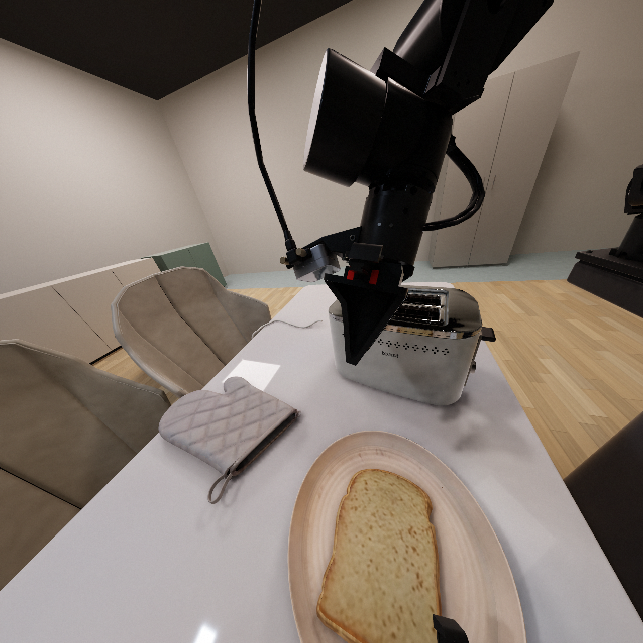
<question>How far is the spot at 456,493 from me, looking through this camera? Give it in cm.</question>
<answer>24.8 centimetres</answer>
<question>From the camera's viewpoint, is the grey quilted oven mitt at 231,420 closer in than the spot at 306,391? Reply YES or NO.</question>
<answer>YES</answer>
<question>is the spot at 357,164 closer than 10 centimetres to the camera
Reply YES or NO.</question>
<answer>NO</answer>
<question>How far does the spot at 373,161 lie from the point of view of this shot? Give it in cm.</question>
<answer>14.4 centimetres</answer>
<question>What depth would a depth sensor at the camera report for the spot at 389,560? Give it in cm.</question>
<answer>20.4 centimetres</answer>
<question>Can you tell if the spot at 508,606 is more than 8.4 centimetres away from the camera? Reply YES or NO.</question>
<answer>YES</answer>
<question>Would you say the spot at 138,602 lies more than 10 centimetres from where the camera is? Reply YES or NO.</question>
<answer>YES</answer>
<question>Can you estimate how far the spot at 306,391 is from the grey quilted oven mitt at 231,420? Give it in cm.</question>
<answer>16.3 centimetres</answer>
